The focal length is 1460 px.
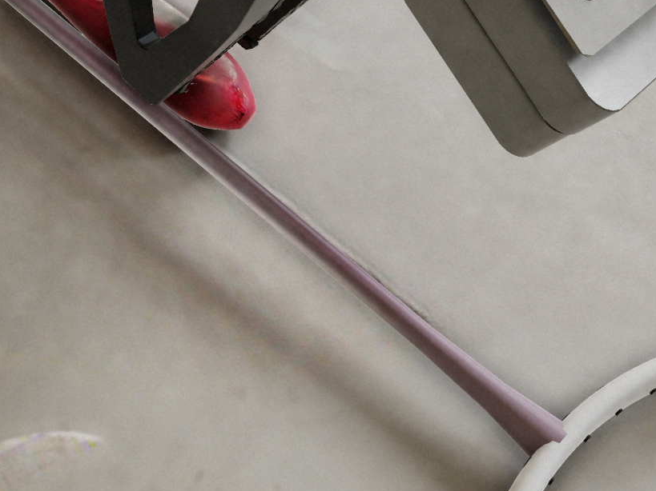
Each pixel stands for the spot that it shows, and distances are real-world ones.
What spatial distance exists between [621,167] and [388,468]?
0.341 feet

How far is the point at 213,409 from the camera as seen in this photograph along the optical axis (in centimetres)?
31.4

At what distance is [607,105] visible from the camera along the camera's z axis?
24.7 centimetres

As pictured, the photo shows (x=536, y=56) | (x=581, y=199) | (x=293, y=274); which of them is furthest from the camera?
(x=581, y=199)

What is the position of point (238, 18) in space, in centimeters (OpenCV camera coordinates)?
(-1.8, -4.5, 28.5)

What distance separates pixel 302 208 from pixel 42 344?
0.069 metres

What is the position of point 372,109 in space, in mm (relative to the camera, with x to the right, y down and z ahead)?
(11, -34, 362)

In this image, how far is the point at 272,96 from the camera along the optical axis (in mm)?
360

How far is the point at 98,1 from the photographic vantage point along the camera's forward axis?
1.142ft

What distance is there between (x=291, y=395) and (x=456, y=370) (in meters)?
0.036

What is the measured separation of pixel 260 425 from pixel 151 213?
2.30 inches

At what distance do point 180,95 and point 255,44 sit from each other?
0.078 ft

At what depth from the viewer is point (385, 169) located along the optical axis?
0.354 meters

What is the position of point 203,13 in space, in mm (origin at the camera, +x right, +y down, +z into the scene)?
(-25, -47, 295)

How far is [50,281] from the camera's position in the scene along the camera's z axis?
0.325 m

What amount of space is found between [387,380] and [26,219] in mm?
90

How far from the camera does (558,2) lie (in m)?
0.242

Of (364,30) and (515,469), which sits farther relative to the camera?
(364,30)

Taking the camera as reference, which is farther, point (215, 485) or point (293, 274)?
point (293, 274)

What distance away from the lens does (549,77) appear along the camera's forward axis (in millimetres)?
247

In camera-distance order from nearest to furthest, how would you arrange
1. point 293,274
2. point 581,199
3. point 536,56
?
point 536,56
point 293,274
point 581,199

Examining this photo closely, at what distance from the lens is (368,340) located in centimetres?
32.8
